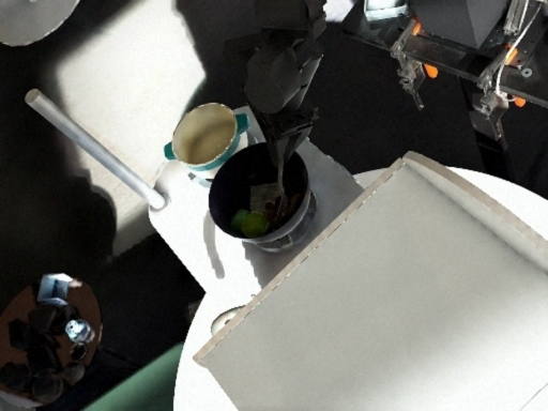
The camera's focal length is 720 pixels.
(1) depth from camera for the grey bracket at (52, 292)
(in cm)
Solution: About 238 cm
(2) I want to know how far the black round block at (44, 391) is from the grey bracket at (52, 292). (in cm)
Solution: About 33 cm
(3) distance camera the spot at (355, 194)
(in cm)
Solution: About 116 cm
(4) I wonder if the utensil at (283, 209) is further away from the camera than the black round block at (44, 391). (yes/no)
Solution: No
